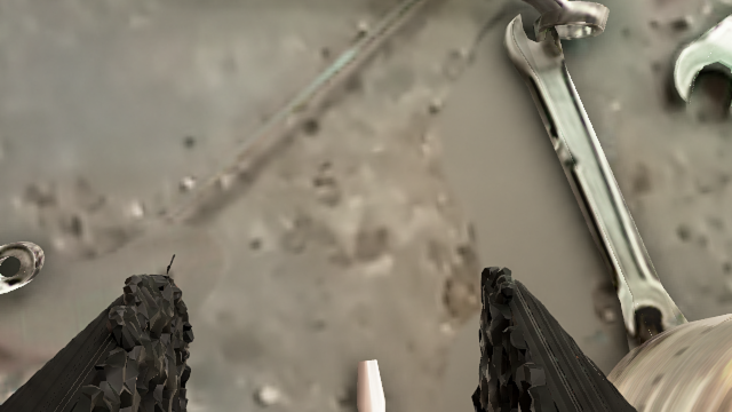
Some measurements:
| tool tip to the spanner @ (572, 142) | 23.9 centimeters |
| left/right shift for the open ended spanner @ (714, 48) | 13.9 centimeters right |
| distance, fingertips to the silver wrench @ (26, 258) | 24.2 centimeters |
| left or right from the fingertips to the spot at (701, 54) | Right |
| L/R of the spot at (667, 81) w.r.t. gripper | Right |
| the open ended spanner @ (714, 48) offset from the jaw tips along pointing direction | 22.4 centimeters |
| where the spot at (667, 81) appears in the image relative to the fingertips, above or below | Above |
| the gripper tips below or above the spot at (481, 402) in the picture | Above |
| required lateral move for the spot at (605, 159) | Right |
